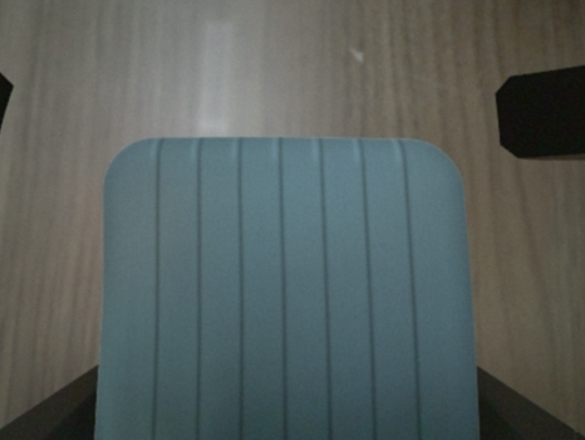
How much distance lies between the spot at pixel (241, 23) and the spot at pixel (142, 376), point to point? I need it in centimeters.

13.0 cm

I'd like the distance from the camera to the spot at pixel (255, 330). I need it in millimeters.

89 mm

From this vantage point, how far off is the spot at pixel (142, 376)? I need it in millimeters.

88 mm

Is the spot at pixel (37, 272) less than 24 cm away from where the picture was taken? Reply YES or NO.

YES

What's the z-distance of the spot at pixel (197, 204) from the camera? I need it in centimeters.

9.1 cm

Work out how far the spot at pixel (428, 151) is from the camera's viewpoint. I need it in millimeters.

94 mm

